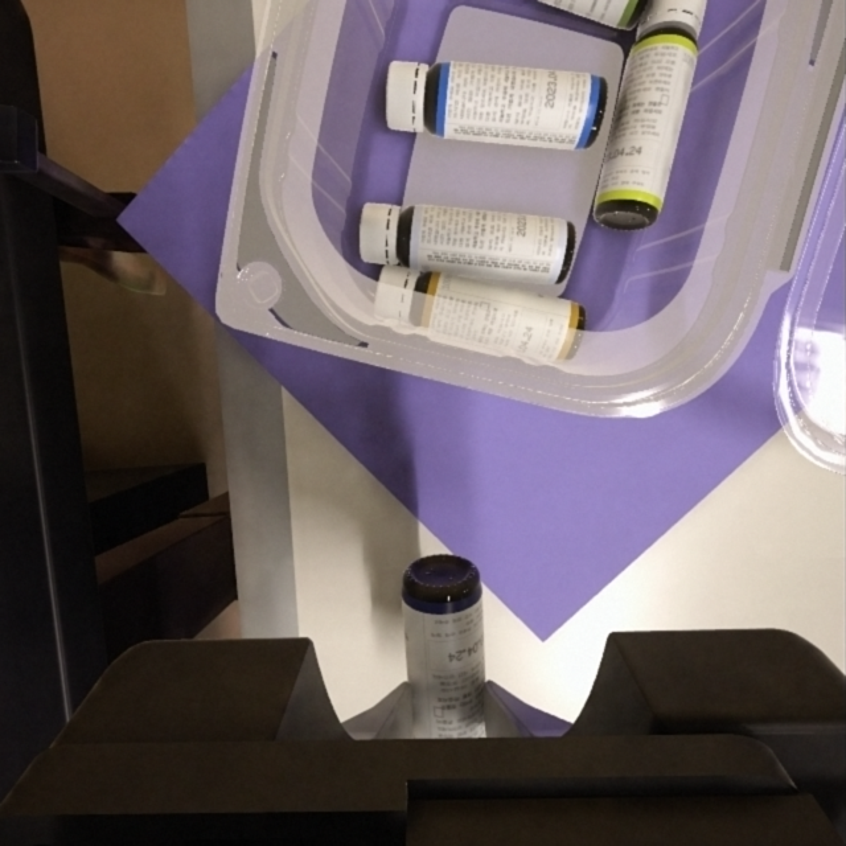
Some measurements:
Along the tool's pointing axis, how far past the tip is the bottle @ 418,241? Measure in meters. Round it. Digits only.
0.08
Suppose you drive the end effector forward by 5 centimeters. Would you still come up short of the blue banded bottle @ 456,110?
yes
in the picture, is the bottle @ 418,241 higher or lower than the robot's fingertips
higher
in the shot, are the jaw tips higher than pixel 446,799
yes
